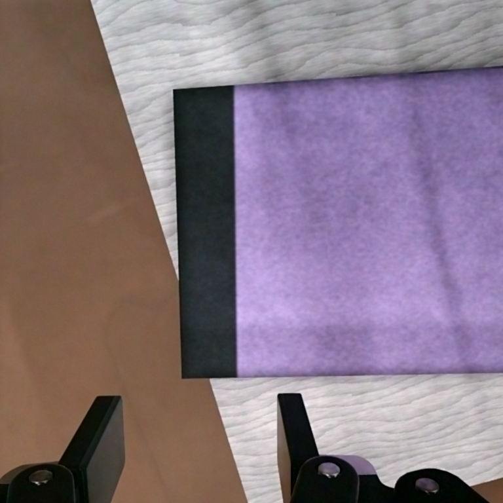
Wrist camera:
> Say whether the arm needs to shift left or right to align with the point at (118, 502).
left
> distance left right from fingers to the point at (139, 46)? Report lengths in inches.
left 1.1 inches
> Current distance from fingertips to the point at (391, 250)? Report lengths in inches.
4.6 inches
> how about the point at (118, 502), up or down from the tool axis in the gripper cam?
down
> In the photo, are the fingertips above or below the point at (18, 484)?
above
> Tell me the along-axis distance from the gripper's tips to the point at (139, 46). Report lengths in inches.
3.3 inches
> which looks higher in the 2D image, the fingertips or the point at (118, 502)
the fingertips
